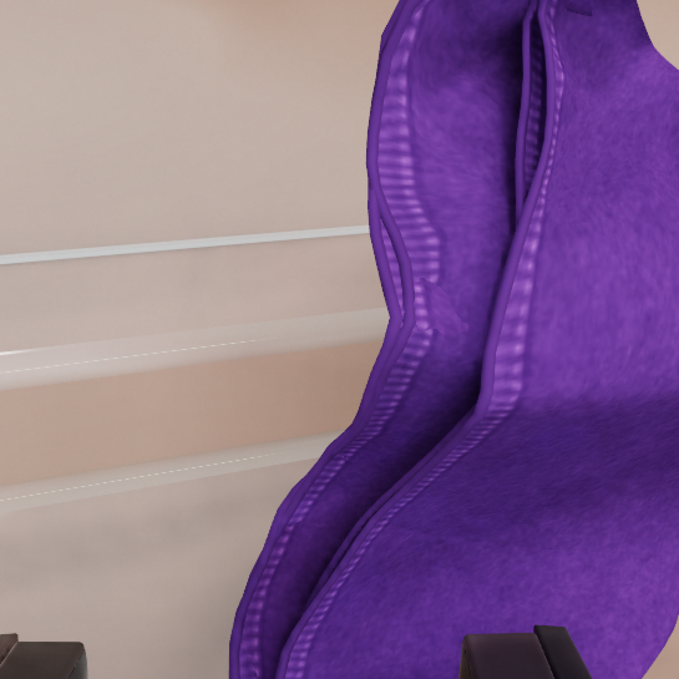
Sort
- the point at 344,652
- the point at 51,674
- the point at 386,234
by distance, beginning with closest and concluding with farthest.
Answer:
the point at 51,674 < the point at 386,234 < the point at 344,652

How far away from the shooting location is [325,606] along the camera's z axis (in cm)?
20.6

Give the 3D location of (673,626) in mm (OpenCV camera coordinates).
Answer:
(74, 63, 238)

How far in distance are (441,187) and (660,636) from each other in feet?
0.39

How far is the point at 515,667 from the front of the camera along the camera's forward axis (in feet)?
0.48

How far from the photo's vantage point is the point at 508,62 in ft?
0.63

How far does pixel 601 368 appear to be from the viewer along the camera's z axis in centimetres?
17.3

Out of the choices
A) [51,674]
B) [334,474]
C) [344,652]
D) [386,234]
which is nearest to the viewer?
[51,674]

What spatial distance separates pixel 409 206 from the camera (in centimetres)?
17.5

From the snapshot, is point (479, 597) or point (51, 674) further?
point (479, 597)

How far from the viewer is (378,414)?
0.17 metres

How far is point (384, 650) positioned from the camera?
8.49 inches

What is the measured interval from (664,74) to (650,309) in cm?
4.8

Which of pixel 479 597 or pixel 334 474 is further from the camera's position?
pixel 479 597

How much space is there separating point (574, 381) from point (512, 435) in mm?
14

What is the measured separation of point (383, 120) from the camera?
0.17m

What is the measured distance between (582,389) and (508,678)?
49 mm

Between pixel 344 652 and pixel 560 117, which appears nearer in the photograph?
pixel 560 117

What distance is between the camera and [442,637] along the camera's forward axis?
0.22 m

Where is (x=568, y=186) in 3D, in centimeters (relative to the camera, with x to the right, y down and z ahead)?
(3.9, -2.6, 18.1)

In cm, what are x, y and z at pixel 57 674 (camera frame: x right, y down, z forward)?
(-3.9, 4.6, 14.8)

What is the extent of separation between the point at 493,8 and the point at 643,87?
3.5 cm

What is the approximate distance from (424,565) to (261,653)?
0.04 meters
